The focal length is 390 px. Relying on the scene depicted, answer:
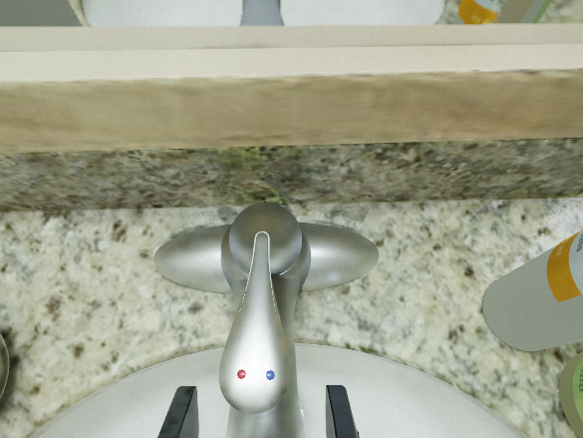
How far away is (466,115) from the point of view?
0.222 meters

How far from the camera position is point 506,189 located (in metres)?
0.306

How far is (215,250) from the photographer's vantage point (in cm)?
27.2

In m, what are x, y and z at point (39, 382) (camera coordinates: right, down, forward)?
(-0.165, 0.107, 0.254)

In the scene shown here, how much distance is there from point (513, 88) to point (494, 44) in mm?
24

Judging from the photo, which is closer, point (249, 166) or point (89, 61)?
point (89, 61)

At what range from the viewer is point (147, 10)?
17.3 cm

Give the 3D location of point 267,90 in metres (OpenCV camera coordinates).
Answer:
(-0.012, -0.064, 0.196)

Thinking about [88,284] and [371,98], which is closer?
[371,98]

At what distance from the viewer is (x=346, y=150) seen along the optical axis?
25.1 cm

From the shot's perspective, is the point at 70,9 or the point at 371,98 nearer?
the point at 70,9

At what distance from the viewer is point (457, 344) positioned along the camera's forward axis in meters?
0.271

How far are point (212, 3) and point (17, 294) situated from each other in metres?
0.245

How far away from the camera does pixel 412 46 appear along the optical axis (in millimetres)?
198

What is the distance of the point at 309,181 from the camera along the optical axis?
0.283 m

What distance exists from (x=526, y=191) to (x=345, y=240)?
0.152 m

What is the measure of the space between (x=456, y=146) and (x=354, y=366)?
241 millimetres
